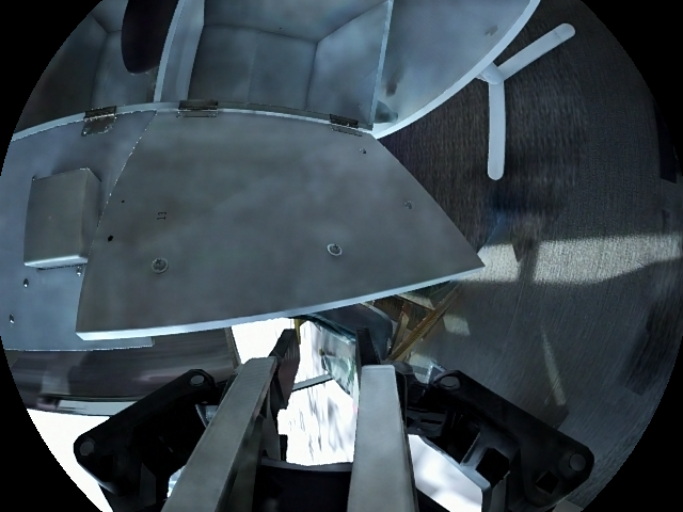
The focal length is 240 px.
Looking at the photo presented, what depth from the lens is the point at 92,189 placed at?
13.3 cm

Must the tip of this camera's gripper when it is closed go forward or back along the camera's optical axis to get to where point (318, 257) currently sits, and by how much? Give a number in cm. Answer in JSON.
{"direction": "forward", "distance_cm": 1.9}

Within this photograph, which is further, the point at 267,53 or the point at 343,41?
the point at 267,53

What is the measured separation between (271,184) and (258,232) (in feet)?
0.16

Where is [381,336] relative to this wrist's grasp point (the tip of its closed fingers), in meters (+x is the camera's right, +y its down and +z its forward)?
(0.165, 0.277, 0.796)

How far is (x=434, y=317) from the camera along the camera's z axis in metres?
0.97

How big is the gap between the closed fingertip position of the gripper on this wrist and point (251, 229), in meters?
0.07

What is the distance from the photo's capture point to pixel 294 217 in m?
0.15

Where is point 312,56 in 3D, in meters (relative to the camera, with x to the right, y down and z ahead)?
(-0.071, -0.485, 0.442)

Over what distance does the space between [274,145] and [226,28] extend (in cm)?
45.6

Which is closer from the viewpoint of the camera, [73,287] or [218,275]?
[218,275]

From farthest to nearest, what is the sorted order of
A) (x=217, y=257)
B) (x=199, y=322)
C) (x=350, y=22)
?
1. (x=350, y=22)
2. (x=217, y=257)
3. (x=199, y=322)

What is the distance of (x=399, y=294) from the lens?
118.6cm

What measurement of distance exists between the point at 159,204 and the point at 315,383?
64.21 inches

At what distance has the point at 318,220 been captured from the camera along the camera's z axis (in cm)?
15.4

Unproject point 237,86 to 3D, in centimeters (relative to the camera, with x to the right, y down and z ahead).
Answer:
(-22.8, -37.1, 40.4)

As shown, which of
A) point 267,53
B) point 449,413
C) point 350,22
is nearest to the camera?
point 449,413

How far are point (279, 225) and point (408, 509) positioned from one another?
0.14 m

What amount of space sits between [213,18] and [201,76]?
0.451 feet

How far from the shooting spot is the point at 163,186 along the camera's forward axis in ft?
0.40

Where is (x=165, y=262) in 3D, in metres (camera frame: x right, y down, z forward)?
(-0.083, 0.003, 0.093)

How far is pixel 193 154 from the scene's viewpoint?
15.4cm

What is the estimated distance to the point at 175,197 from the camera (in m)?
0.12

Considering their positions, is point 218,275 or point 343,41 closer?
point 218,275

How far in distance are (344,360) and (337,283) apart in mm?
1211

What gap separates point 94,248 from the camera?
7.8 centimetres

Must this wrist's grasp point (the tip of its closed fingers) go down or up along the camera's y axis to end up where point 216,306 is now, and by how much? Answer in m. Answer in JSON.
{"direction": "up", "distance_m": 0.020}
